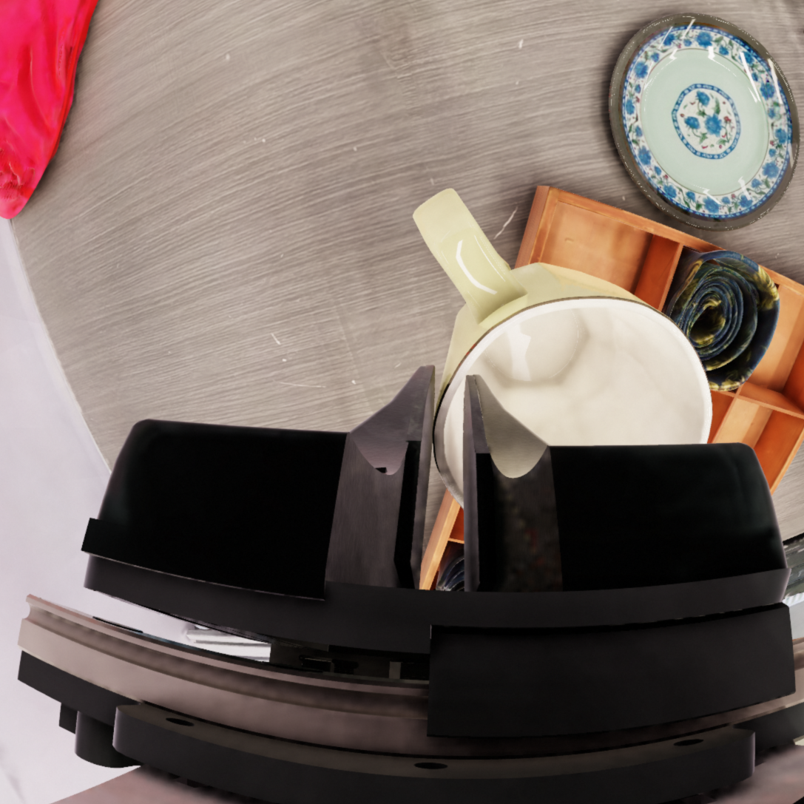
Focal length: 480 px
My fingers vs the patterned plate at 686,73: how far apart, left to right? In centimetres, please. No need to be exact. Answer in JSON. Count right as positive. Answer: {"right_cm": 16}
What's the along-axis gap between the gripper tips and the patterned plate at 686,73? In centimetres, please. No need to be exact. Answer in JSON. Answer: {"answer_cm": 23}
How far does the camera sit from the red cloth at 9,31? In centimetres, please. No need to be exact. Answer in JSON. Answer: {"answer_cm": 22}
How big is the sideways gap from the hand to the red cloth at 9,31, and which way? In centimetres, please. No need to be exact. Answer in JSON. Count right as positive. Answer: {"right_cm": -36}
